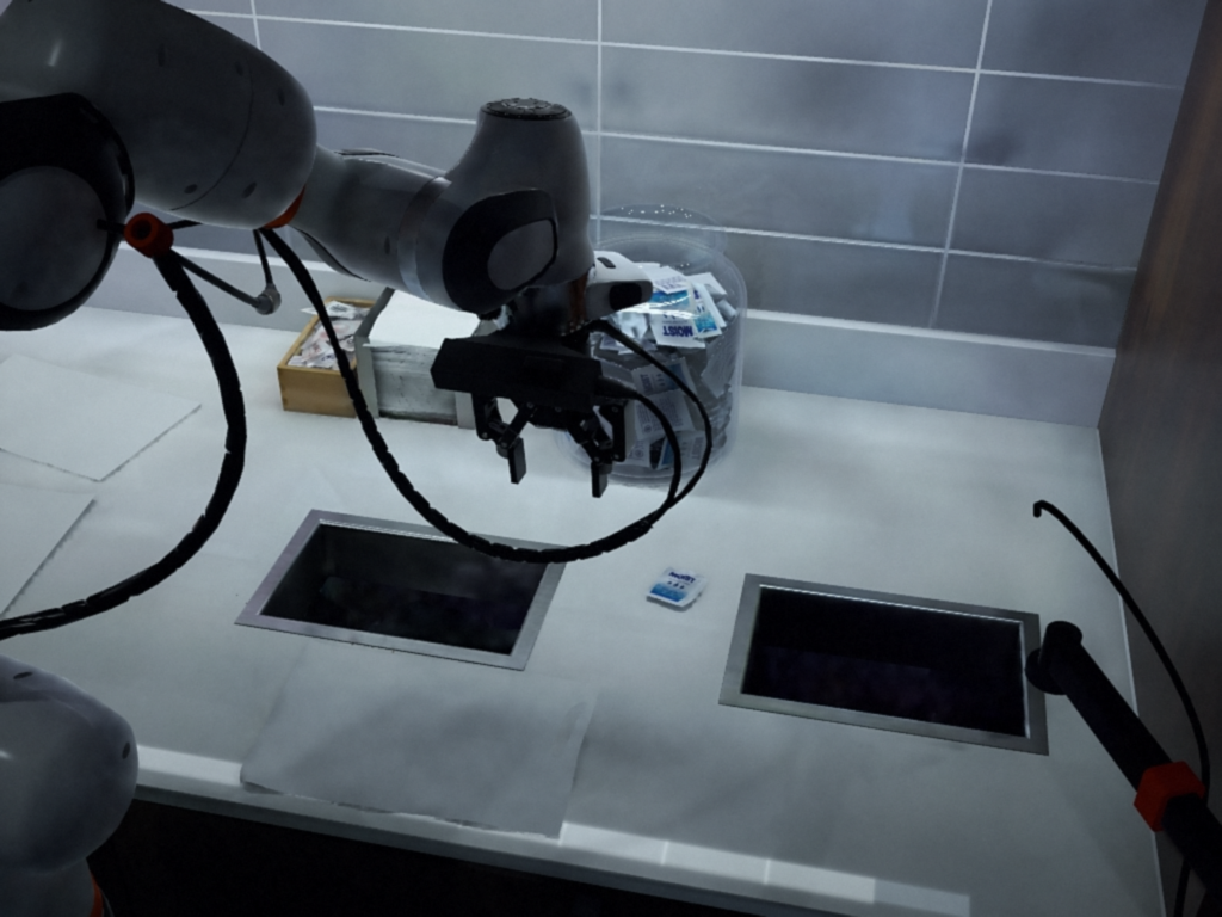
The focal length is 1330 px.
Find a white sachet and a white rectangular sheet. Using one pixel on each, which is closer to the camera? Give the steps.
White sachet: at (680, 594), depth ≈ 131.9 cm
White rectangular sheet: at (418, 721), depth ≈ 117.8 cm
Comparison: 117.8 < 131.9
Closer to the camera: white rectangular sheet
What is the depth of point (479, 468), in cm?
150.3
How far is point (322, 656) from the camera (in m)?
1.25
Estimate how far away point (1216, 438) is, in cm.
106.2
